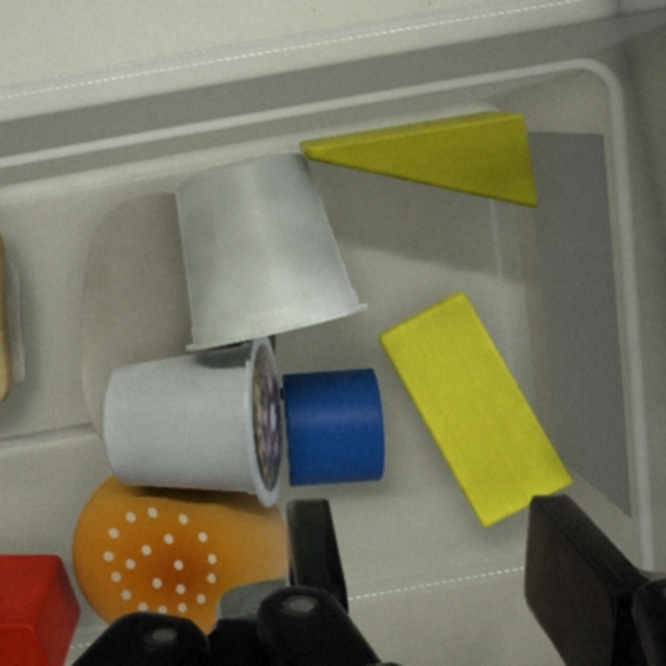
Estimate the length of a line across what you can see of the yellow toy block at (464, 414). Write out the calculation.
True size ≈ 3.0 cm
Endpoints: (430, 434), (517, 385)
Size in pixels = sqrt((517 - 430)^2 + (434 - 385)^2) = 100 px
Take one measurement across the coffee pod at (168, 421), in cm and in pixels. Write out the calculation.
True size ≈ 5.3 cm
Endpoints: (103, 421), (283, 421)
Size in pixels = 283 - 103 = 180 px
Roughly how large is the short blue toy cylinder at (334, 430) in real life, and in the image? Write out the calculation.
True size ≈ 3.5 cm
Endpoints: (330, 370), (338, 484)
Size in pixels = sqrt((338 - 330)^2 + (484 - 370)^2) = 114 px
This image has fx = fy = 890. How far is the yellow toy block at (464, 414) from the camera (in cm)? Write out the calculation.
Distance from the camera = focal length * true size / size in pixels = 890 * 3.0 / 100 = 26.7 cm
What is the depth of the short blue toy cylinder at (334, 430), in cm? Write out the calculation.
Distance from the camera = focal length * true size / size in pixels = 890 * 3.5 / 114 = 27.3 cm
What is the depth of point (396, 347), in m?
0.272
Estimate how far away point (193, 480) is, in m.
0.246
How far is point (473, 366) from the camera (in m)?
0.268
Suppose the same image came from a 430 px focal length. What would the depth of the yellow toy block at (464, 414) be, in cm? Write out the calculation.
Distance from the camera = focal length * true size / size in pixels = 430 * 3.0 / 100 = 12.9 cm
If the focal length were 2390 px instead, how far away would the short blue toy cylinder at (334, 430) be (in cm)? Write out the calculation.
Distance from the camera = focal length * true size / size in pixels = 2390 * 3.5 / 114 = 73.4 cm
